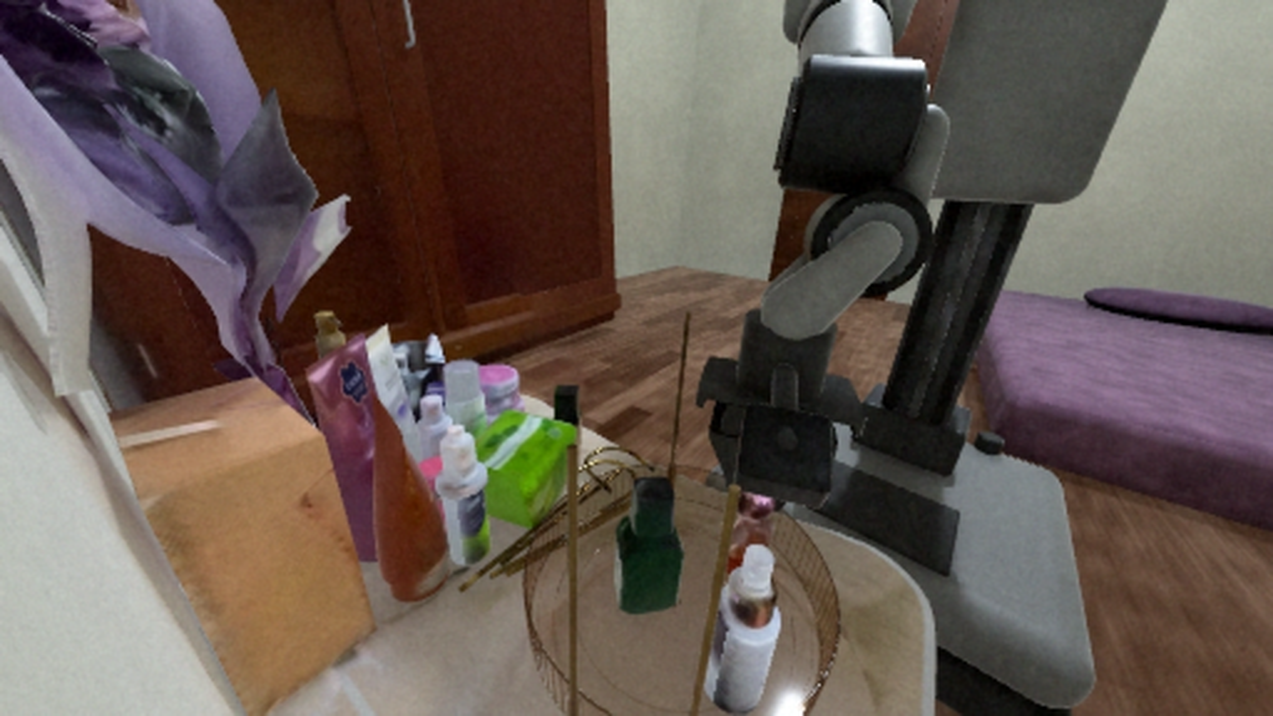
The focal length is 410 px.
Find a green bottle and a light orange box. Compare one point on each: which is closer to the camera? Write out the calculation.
Green bottle: pixel (655, 590), depth ≈ 31.5 cm
Light orange box: pixel (220, 456), depth ≈ 23.2 cm
Depths: 23.2 < 31.5
Answer: light orange box
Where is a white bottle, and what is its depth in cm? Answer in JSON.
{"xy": [453, 495], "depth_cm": 34.7}
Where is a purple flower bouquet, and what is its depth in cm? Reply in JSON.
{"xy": [83, 125], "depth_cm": 18.0}
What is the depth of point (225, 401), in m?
0.286
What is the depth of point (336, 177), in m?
0.971
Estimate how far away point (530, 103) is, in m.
1.323
